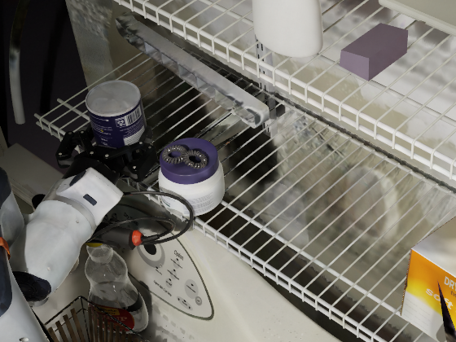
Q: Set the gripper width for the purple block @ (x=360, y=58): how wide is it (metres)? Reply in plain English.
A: I'd estimate 0.05 meters.
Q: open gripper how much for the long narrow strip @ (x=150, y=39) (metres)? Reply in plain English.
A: Something like 0.05 meters.
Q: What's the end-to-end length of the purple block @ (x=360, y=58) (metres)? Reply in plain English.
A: Probably 0.08 meters.
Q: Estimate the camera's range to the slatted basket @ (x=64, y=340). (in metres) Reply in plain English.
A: Somewhere near 1.62 meters.
